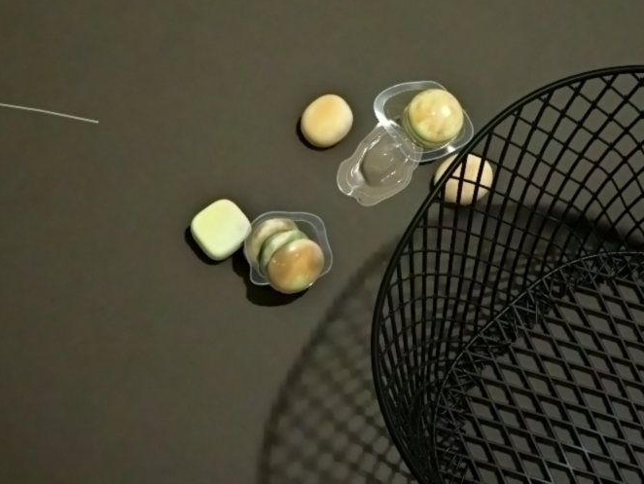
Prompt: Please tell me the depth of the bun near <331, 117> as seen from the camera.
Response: 73.5cm

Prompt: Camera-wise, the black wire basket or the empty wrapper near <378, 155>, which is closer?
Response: The black wire basket

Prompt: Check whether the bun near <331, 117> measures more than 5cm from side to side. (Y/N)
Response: N

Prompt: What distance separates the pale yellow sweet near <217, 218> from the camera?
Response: 71.4cm

